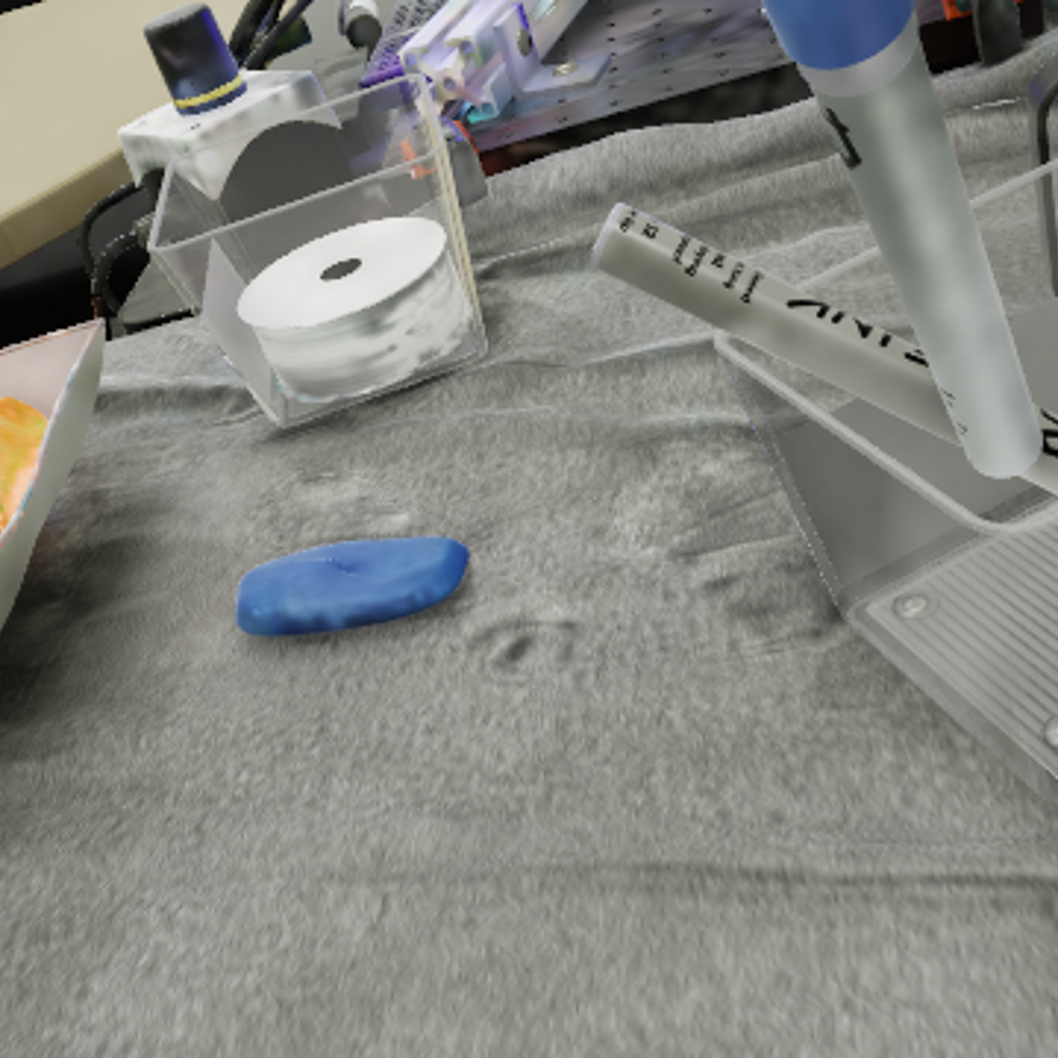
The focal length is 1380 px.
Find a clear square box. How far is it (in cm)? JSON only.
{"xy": [324, 207], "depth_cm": 43.6}
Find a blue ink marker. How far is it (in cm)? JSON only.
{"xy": [774, 330], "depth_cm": 27.5}
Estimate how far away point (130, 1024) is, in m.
0.290
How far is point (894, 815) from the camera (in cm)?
27.9
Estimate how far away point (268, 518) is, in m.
0.440
